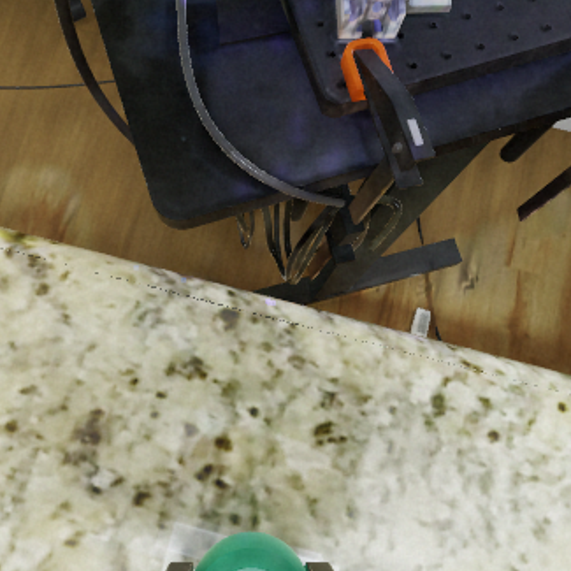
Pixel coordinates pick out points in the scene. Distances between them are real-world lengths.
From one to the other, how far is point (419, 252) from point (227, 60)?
32.29 inches

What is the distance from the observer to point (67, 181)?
3.403 ft

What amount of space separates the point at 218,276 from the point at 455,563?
92.9 centimetres

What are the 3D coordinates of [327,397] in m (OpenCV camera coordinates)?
(0.013, 0.042, 0.126)

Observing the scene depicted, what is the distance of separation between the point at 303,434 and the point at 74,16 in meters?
1.455

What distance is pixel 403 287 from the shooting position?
3.500ft

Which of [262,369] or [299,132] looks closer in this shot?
[262,369]

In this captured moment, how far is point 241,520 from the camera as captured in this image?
0.353 ft

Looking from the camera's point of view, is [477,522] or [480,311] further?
[480,311]

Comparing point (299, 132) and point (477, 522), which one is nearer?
point (477, 522)

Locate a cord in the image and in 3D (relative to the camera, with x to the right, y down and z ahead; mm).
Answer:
(266, 178), at (-18, -64, 275)

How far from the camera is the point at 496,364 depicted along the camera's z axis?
14.0 centimetres

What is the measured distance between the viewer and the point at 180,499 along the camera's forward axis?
10.7cm

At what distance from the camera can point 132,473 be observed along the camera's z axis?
108 millimetres

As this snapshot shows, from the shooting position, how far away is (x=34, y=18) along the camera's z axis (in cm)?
119.6

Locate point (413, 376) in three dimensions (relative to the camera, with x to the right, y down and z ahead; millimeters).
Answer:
(43, 35, 133)

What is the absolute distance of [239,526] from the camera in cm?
10.7

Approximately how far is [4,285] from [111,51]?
24.7 centimetres
